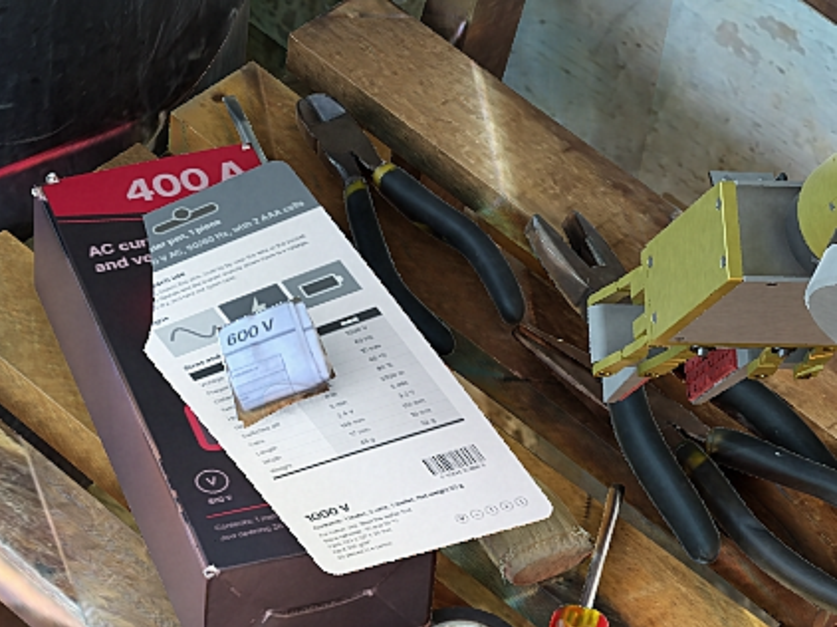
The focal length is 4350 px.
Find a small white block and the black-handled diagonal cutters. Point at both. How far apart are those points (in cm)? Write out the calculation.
Small white block: at (288, 340), depth ≈ 180.3 cm
Black-handled diagonal cutters: at (340, 151), depth ≈ 199.6 cm
Gap in the image plane ≈ 9.7 cm
Depth gap = 199.6 − 180.3 = 19.3 cm
Straight-line distance = √(gap in the image plane² + depth gap²) = √(9.7² + 19.3²) = 21.6 cm
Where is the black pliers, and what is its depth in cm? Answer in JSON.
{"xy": [639, 431], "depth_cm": 186.6}
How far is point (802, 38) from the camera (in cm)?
211.3
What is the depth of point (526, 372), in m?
1.929
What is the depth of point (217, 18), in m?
2.070
